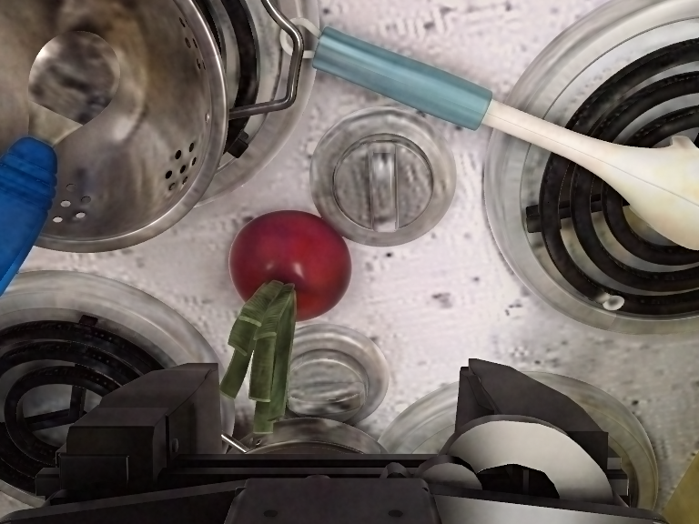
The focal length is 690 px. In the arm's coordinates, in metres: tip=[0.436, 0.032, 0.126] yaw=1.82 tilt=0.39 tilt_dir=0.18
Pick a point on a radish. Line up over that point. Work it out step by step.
Radish: pixel (308, 258)
Going straight down, the gripper lands at: (352, 213)
Error right in the image ≈ -0.015 m
Error up in the image ≈ -0.012 m
Image right, in the arm's axes = (cos(yaw), sin(yaw)) = (cos(1.82), sin(1.82)) = (-0.247, 0.969)
Image up, in the arm's axes = (-sin(yaw), cos(yaw)) = (-0.969, -0.247)
Move = error right × image right + error up × image up = -0.015 × (-0.247, 0.969) + (-0.012) × (-0.969, -0.247) = (0.015, -0.012) m
New position = tip + move = (0.436, 0.032) + (0.015, -0.012) = (0.451, 0.020) m
Length of the move = √(0.015² + (-0.012)²) = 0.019 m
Lined up before the move (within 0.02 m)? 0.019 < 0.02, so yes
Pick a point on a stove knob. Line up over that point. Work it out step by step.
Stove knob: pixel (329, 385)
Going straight down, the gripper lands at: (352, 213)
Error right in the image ≈ -0.010 m
Error up in the image ≈ -0.074 m
Image right, in the arm's axes = (cos(yaw), sin(yaw)) = (cos(1.82), sin(1.82)) = (-0.247, 0.969)
Image up, in the arm's axes = (-sin(yaw), cos(yaw)) = (-0.969, -0.247)
Move = error right × image right + error up × image up = -0.010 × (-0.247, 0.969) + (-0.074) × (-0.969, -0.247) = (0.074, 0.009) m
New position = tip + move = (0.436, 0.032) + (0.074, 0.009) = (0.510, 0.041) m
Length of the move = √(0.074² + 0.009²) = 0.075 m
Lined up before the move (within 0.02 m)? 0.075 ≥ 0.02, so no
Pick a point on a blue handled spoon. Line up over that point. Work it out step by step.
Blue handled spoon: pixel (73, 99)
Going straight down, the gripper lands at: (352, 213)
Error right in the image ≈ -0.085 m
Error up in the image ≈ 0.053 m
Image right, in the arm's axes = (cos(yaw), sin(yaw)) = (cos(1.82), sin(1.82)) = (-0.247, 0.969)
Image up, in the arm's axes = (-sin(yaw), cos(yaw)) = (-0.969, -0.247)
Move = error right × image right + error up × image up = -0.085 × (-0.247, 0.969) + 0.053 × (-0.969, -0.247) = (-0.030, -0.095) m
New position = tip + move = (0.436, 0.032) + (-0.030, -0.095) = (0.406, -0.063) m
Length of the move = √((-0.030)² + (-0.095)²) = 0.100 m
Lined up before the move (within 0.02 m)? 0.100 ≥ 0.02, so no
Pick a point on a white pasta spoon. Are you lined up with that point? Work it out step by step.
White pasta spoon: pixel (439, 91)
Going straight down, the gripper lands at: (352, 213)
Error right in the image ≈ 0.028 m
Error up in the image ≈ 0.053 m
Image right, in the arm's axes = (cos(yaw), sin(yaw)) = (cos(1.82), sin(1.82)) = (-0.247, 0.969)
Image up, in the arm's axes = (-sin(yaw), cos(yaw)) = (-0.969, -0.247)
Move = error right × image right + error up × image up = 0.028 × (-0.247, 0.969) + 0.053 × (-0.969, -0.247) = (-0.058, 0.014) m
New position = tip + move = (0.436, 0.032) + (-0.058, 0.014) = (0.378, 0.046) m
Length of the move = √((-0.058)² + 0.014²) = 0.060 m
Lined up (within 0.02 m)? 0.060 ≥ 0.02, so no
